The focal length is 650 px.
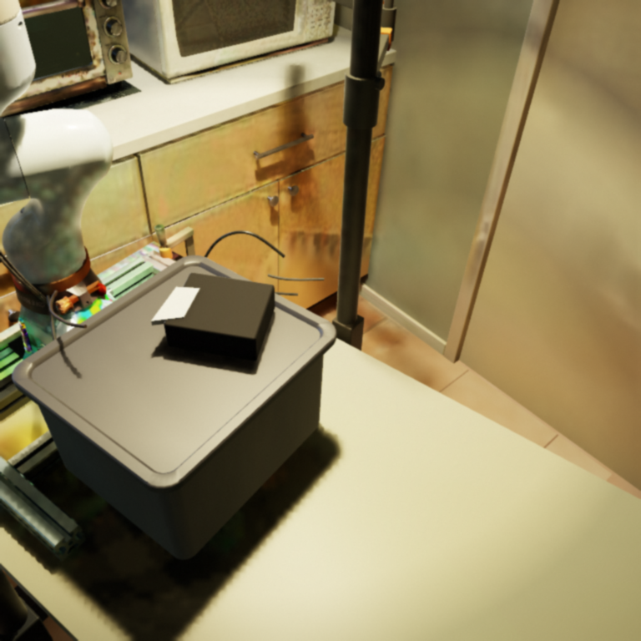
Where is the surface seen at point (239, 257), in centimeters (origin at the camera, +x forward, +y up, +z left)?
(184.9, 17.9, 23.2)

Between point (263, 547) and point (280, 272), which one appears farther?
point (280, 272)

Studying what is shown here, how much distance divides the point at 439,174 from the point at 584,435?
0.905 metres

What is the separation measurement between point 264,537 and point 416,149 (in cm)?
138.0

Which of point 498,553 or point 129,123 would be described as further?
point 129,123

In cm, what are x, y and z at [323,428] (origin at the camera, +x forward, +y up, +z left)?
(103.4, -17.2, -0.5)

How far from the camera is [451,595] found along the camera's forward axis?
0.838 metres

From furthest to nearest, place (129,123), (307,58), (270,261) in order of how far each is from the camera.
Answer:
(270,261) → (307,58) → (129,123)

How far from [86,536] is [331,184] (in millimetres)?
1331

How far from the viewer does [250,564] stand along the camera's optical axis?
0.863 meters

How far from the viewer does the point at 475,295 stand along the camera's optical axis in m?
2.040

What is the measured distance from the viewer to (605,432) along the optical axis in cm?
190.9

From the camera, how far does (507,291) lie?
194.8cm

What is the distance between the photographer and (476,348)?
216.3 centimetres

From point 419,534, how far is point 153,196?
100.4cm

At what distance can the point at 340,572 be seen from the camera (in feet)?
2.812

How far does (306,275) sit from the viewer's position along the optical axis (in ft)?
6.974

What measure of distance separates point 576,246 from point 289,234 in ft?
2.641

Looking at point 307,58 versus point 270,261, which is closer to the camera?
point 307,58

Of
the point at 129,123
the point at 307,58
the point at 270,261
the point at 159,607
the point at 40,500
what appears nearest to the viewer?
the point at 159,607

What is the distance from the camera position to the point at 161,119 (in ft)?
4.827

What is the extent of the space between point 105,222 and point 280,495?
827mm

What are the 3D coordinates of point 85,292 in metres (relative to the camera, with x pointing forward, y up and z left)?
(0.998, 0.043, 0.361)
